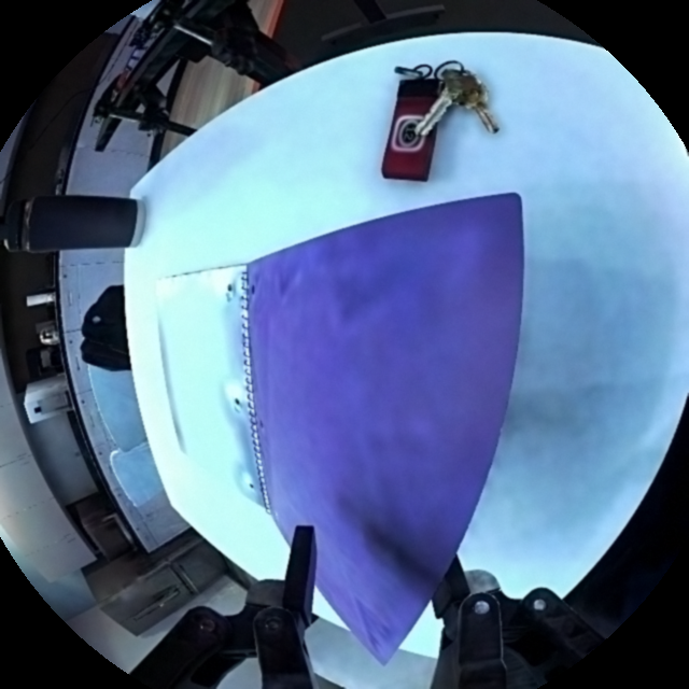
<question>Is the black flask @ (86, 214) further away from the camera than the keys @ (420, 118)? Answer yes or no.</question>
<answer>Yes.</answer>
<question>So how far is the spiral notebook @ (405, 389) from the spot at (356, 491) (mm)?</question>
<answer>54 millimeters.</answer>
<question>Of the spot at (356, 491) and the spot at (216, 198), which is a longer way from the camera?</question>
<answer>The spot at (216, 198).</answer>
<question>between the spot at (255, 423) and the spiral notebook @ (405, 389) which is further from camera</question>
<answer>The spot at (255, 423).</answer>
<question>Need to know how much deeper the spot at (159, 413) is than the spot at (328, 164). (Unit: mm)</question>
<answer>227 millimeters.</answer>
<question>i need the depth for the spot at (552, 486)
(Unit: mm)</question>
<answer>127 millimeters.</answer>
